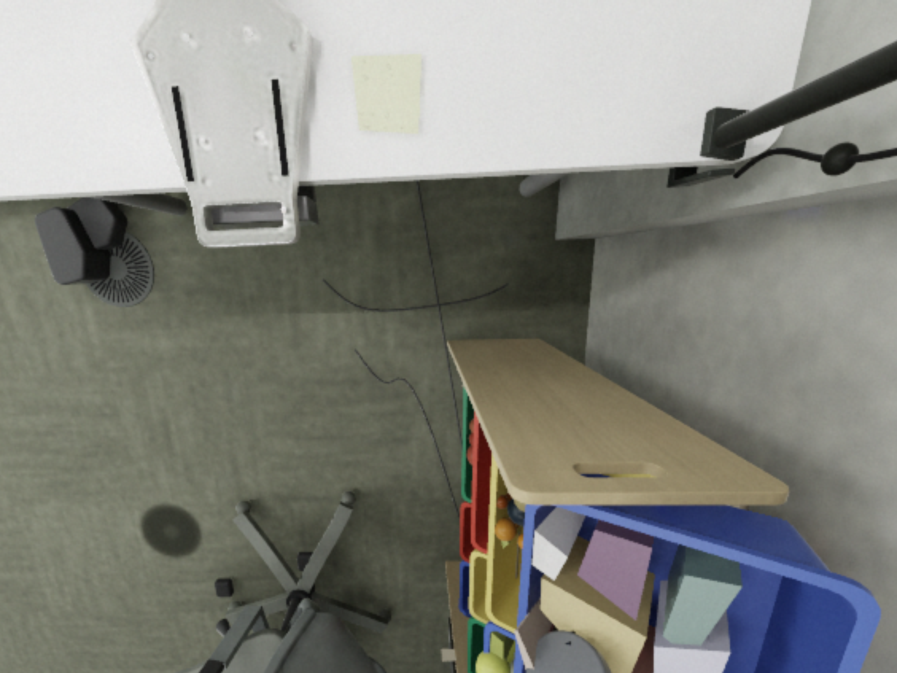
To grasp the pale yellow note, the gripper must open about 7.3 cm.
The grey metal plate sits 44.9 cm from the camera.
